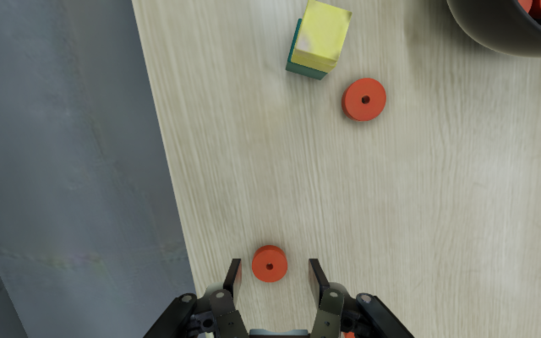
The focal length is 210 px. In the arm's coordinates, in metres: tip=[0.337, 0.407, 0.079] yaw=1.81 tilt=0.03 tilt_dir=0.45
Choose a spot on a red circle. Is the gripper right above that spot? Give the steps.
Red circle: pixel (275, 261)
Where the gripper would land: (273, 243)
Gap right in the image ≈ 0.002 m
Gap up in the image ≈ -0.013 m
Image right, in the arm's axes = (cos(yaw), sin(yaw)) = (cos(1.81), sin(1.81)) = (-0.237, 0.972)
Image up, in the arm's axes = (-sin(yaw), cos(yaw)) = (-0.972, -0.237)
Move = gap right · image right + gap up · image up = 0.002 · (-0.237, 0.972) + (-0.013) · (-0.972, -0.237) = (0.012, 0.005) m
Goal = tip + move = (0.337, 0.407) + (0.012, 0.005) = (0.349, 0.412) m
Length of the move = √(0.012² + 0.005²) = 0.013 m
Lined up (within 0.02 m)? 0.013 < 0.02, so yes
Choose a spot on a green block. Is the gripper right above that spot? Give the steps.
Green block: pixel (319, 76)
Where the gripper would land: (273, 243)
Gap right in the image ≈ 0.038 m
Gap up in the image ≈ 0.160 m
Image right, in the arm's axes = (cos(yaw), sin(yaw)) = (cos(1.81), sin(1.81)) = (-0.237, 0.972)
Image up, in the arm's axes = (-sin(yaw), cos(yaw)) = (-0.972, -0.237)
Move = gap right · image right + gap up · image up = 0.038 · (-0.237, 0.972) + 0.160 · (-0.972, -0.237) = (-0.165, -0.001) m
Goal = tip + move = (0.337, 0.407) + (-0.165, -0.001) = (0.172, 0.406) m
Length of the move = √((-0.165)² + (-0.001)²) = 0.165 m
Lined up (within 0.02 m)? 0.165 ≥ 0.02, so no
